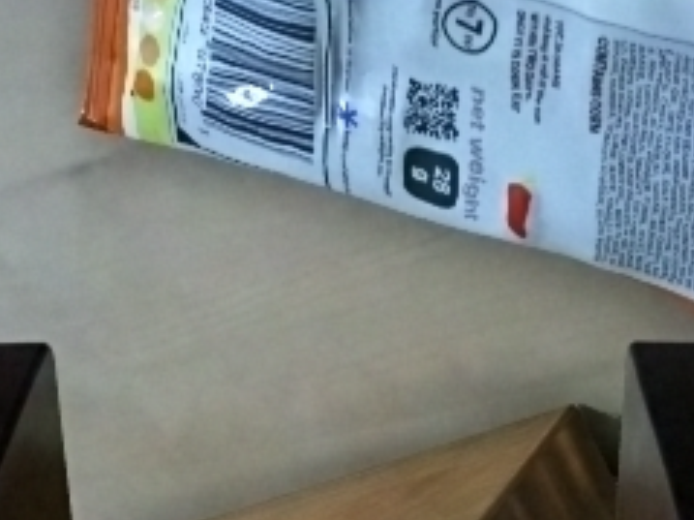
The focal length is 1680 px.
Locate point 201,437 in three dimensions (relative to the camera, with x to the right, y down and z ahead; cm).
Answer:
(-3.1, 3.8, 35.7)

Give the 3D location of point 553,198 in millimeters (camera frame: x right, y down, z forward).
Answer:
(35, -10, 283)

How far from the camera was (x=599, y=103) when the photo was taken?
269mm

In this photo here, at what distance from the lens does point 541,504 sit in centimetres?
28.9

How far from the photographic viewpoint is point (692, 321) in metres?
0.297

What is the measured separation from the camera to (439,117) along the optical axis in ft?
0.941

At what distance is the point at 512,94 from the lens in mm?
277

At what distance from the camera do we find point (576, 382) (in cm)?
31.2

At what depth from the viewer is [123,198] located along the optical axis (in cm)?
34.4

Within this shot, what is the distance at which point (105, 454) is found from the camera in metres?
0.371

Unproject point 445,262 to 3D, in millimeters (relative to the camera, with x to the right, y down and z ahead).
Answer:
(19, 1, 315)

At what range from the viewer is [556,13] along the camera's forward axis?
0.870ft
